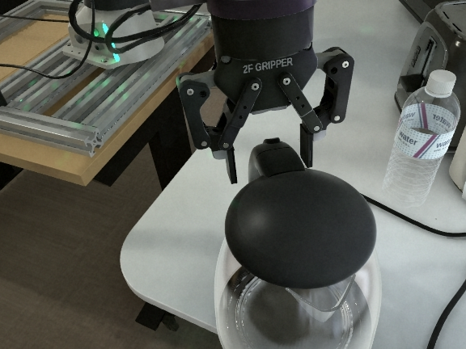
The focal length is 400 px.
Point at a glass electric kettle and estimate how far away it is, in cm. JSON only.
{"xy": [272, 259], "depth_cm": 27.4}
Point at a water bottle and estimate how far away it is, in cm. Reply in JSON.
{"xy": [426, 145], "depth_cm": 47.7}
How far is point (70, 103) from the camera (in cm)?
77.4
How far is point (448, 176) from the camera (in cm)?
60.2
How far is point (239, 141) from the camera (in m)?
0.692
